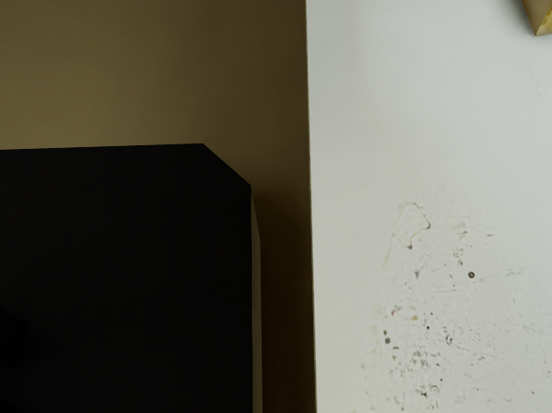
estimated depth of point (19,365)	0.777 meters
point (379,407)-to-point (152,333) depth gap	0.499 meters
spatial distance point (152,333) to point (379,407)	0.537 meters
